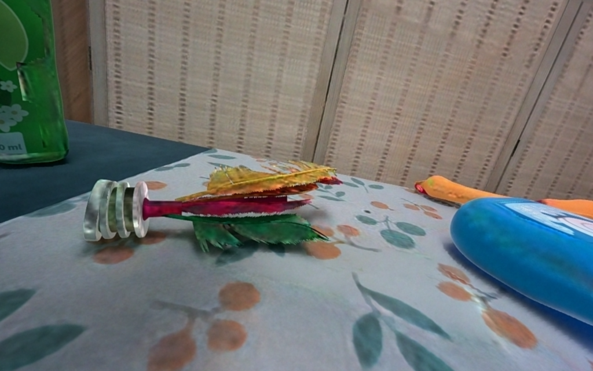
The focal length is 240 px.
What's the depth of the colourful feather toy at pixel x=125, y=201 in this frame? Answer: 15.0 cm.
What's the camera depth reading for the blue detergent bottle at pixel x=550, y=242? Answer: 16.0 cm.
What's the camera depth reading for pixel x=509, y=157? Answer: 59.3 cm.
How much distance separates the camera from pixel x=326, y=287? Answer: 15.2 cm.
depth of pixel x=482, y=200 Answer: 21.4 cm.
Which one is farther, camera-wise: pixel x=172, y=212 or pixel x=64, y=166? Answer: Pixel x=64, y=166.
